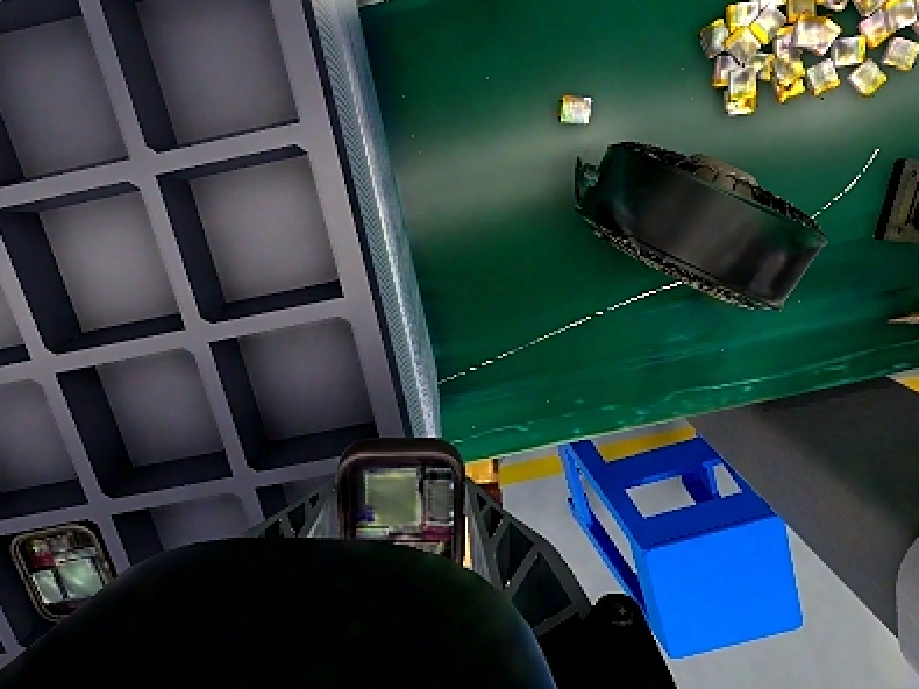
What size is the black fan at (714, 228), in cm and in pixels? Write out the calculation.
Actual size ≈ 13.6 cm
Edges: (576, 159), (804, 273)
Apparent size = √((804 − 576)² + (273 − 159)²) = 255 px
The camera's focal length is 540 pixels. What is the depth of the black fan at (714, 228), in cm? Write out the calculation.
Distance = focal length × actual size / apparent size = 540 × 13.6 / 255 = 28.8 cm
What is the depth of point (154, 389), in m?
0.20
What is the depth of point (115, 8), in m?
0.17
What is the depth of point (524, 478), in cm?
128.2
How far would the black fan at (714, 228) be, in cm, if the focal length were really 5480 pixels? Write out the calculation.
Distance = focal length × actual size / apparent size = 5480 × 13.6 / 255 = 292.3 cm
